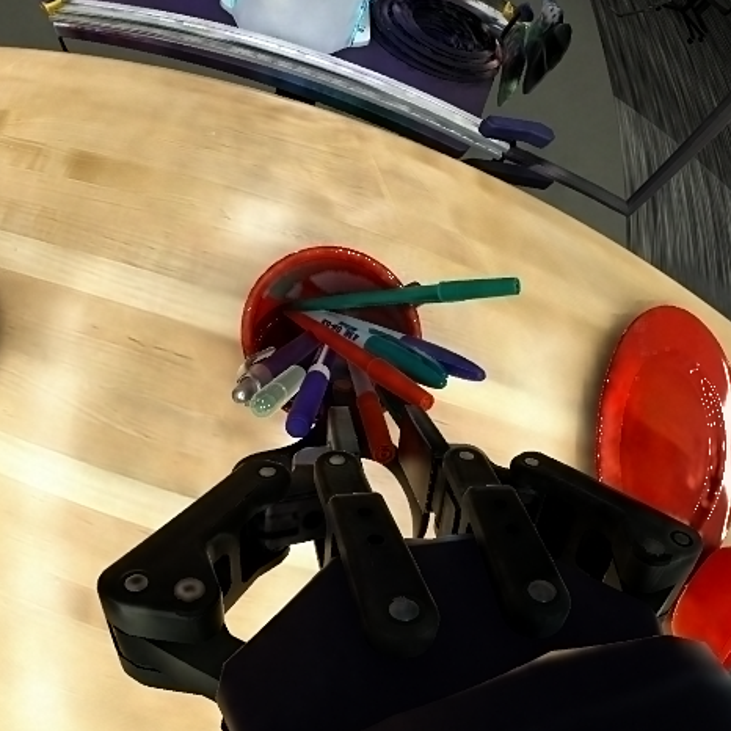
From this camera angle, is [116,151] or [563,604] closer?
[563,604]

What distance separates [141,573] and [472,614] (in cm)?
6.0

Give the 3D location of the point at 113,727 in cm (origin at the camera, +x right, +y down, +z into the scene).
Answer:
(-15.6, 25.0, 22.3)

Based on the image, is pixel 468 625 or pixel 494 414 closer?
pixel 468 625

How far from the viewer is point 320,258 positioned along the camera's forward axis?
0.23 meters

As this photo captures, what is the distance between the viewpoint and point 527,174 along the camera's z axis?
0.55 m

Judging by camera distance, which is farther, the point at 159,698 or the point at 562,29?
the point at 562,29

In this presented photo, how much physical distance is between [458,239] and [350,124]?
0.411 ft

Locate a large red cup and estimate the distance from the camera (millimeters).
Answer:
[720, 618], 297 millimeters

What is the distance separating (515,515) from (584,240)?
1.261 feet

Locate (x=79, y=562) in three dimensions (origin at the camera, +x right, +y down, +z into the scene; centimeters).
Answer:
(-17.3, 12.6, 23.9)

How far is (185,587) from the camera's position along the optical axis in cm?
7.2

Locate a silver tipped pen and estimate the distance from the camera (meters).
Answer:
[247,385], 0.183 meters

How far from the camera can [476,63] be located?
50.8cm

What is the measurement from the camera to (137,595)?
6.8cm

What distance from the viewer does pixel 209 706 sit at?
24.7cm

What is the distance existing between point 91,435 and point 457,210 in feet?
1.03

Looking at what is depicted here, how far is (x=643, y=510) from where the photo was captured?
101 millimetres

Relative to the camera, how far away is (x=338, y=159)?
33.9 centimetres
